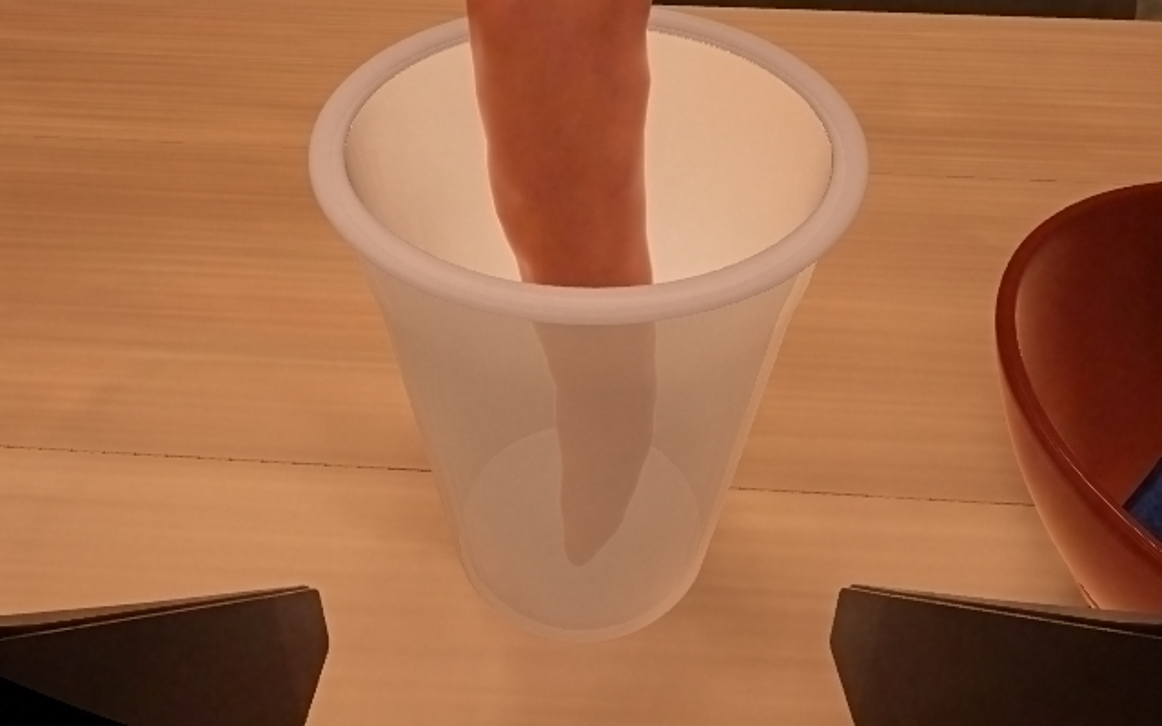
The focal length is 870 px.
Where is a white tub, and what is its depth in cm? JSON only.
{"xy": [578, 438], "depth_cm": 14.0}
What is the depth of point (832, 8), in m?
0.69
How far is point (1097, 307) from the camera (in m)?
0.22
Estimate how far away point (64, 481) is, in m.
0.24
